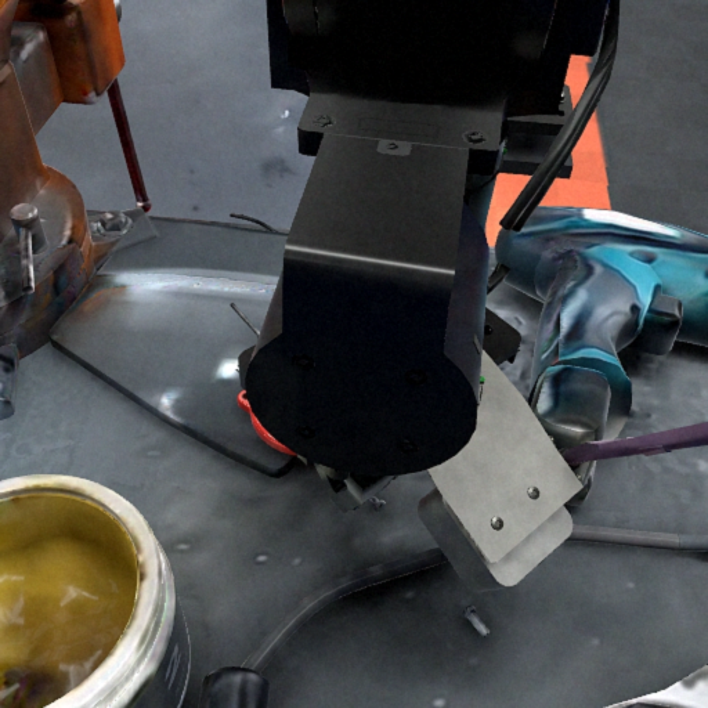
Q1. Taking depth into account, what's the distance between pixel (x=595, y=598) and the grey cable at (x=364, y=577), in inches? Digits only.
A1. 4.2

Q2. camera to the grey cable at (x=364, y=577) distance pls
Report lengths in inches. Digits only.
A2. 13.9

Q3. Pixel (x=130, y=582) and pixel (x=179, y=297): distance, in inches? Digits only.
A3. 8.1

